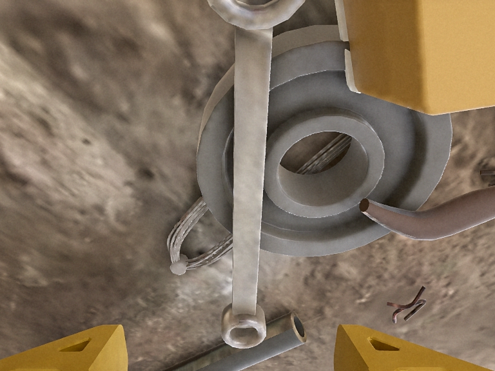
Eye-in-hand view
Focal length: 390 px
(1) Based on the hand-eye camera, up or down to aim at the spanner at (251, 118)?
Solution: up
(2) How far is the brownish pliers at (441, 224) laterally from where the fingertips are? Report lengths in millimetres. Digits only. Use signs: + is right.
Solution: +110
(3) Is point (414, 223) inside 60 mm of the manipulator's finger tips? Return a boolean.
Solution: false
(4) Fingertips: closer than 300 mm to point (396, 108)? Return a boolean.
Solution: true
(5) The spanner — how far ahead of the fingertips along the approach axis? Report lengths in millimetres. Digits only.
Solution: 93
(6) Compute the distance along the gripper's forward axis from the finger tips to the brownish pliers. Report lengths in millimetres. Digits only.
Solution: 109
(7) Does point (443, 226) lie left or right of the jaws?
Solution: right
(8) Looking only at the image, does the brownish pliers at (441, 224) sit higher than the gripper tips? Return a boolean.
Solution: true
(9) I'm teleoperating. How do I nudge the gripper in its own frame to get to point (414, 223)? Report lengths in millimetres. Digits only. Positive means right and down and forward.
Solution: (+93, +31, +104)
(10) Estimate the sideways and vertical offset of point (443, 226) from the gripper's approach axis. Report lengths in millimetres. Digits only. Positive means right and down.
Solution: (+111, +35)
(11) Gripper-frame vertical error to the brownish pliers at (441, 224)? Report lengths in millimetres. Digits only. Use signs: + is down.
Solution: +34
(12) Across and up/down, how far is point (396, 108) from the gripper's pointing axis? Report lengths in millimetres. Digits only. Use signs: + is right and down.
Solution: (+76, -26)
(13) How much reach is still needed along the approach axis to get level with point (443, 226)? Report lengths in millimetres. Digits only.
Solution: 109
